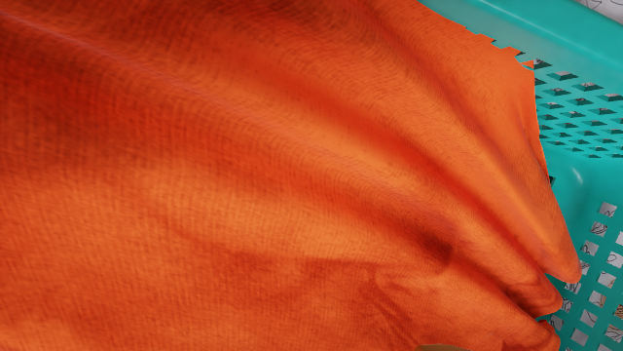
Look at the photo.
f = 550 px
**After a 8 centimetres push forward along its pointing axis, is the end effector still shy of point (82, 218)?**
nope

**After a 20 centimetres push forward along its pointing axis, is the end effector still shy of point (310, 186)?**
nope

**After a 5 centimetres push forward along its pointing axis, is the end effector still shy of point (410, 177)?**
yep

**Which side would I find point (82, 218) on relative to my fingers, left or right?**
left

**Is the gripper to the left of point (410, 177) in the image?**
yep

